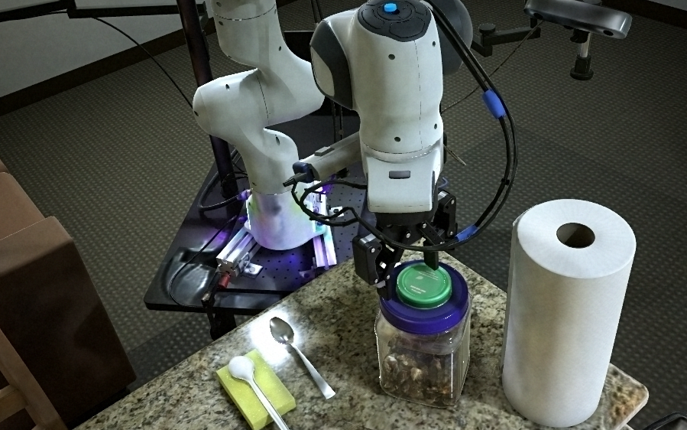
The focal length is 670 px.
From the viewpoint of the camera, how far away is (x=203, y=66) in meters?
1.502

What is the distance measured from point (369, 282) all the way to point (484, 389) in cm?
29.2

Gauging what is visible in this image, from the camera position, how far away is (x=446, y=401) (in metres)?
0.904

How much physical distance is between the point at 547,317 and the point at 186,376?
54.3 centimetres

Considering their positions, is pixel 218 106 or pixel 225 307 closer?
pixel 218 106

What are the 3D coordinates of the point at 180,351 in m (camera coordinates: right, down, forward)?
(-0.561, 0.470, 2.321)

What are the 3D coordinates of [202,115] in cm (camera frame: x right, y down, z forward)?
(-26.0, -18.2, 124.0)

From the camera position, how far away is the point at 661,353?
2.122 m

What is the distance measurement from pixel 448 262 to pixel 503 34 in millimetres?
567

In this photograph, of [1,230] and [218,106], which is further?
[1,230]

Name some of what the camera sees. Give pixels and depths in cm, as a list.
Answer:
- white paper towel roll (554,328): 76.8 cm
- white plastic spoon (236,365): 97.9 cm
- metal spoon (277,331): 105.3 cm
- yellow sponge (258,414): 92.2 cm

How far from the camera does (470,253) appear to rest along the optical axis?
2.558 m

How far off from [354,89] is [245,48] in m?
0.543

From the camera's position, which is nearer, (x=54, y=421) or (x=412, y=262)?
(x=412, y=262)

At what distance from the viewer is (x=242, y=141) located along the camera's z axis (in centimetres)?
128.4

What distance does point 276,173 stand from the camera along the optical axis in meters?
1.345

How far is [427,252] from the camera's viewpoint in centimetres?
84.8

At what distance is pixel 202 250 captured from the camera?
1576mm
